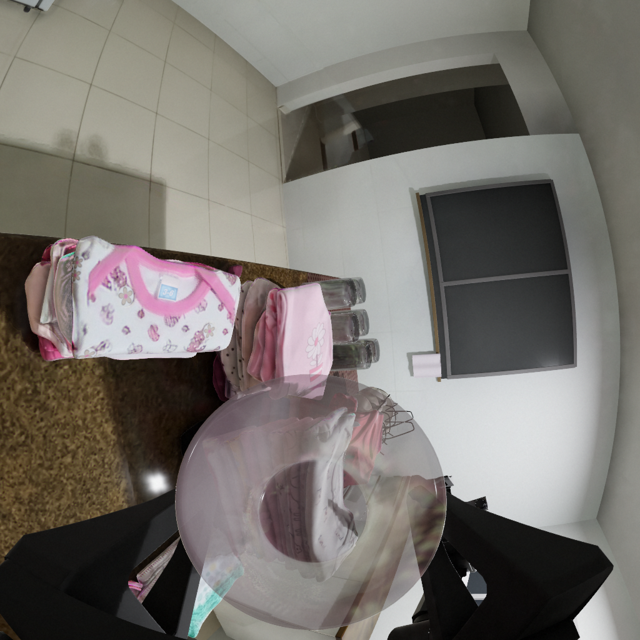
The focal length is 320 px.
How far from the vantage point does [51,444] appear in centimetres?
22.2

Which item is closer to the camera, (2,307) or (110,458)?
(2,307)

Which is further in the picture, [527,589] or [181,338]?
[181,338]

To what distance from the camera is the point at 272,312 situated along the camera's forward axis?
41.4cm

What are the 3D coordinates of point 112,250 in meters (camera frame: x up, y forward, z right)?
(0.056, 0.214, -0.169)

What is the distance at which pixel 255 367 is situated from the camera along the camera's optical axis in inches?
16.22

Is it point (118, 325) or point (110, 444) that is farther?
point (110, 444)

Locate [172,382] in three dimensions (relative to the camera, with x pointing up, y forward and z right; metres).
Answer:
(-0.086, 0.392, -0.201)

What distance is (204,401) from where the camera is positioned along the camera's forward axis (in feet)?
1.454

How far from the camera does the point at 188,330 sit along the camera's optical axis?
1.000ft

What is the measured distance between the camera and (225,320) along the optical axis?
350 mm

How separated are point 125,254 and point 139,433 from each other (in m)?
0.229

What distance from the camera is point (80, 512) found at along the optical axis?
23.0cm

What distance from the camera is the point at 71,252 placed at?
199mm

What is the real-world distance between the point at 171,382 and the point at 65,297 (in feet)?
0.710

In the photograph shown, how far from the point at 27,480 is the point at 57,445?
54 mm

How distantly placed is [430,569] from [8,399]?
35.0cm
